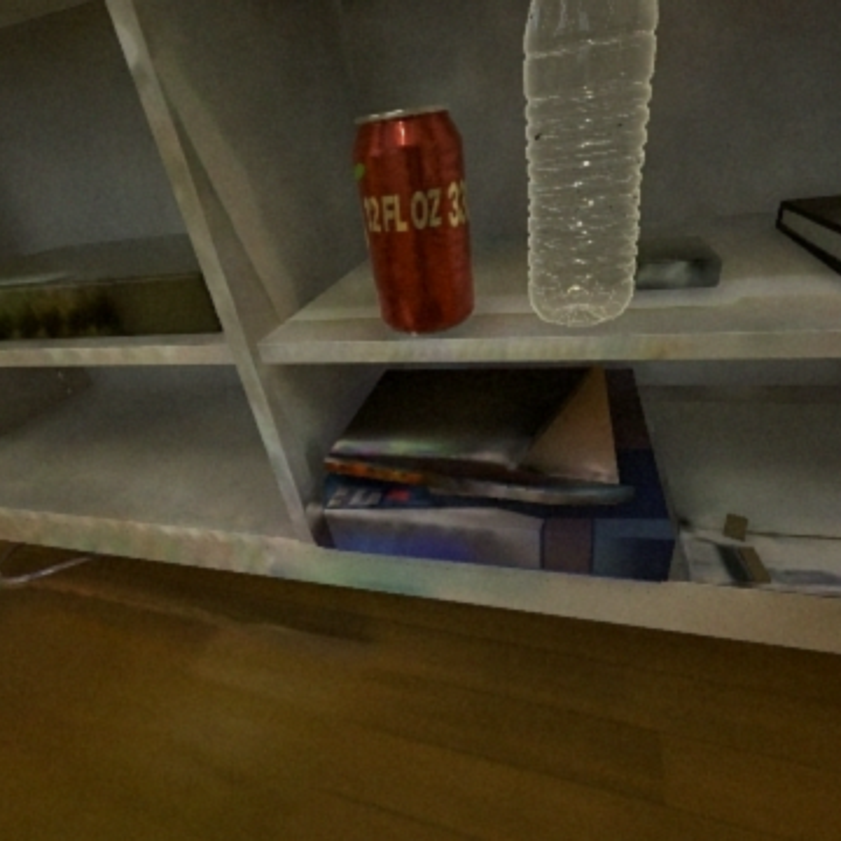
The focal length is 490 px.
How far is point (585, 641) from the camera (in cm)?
50.8
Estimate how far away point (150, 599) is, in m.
0.637
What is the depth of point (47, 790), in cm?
45.1
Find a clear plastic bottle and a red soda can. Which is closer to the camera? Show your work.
Clear plastic bottle: at (571, 190), depth ≈ 24.5 cm
Red soda can: at (407, 272), depth ≈ 28.5 cm
Depths: 24.5 < 28.5
Answer: clear plastic bottle
